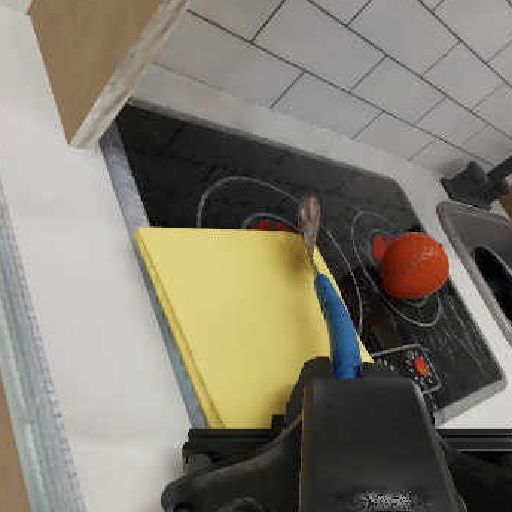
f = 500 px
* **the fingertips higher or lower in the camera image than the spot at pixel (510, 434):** higher
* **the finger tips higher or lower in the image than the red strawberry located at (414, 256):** lower
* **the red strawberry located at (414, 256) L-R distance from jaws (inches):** right 2
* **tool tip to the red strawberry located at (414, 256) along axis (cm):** 11
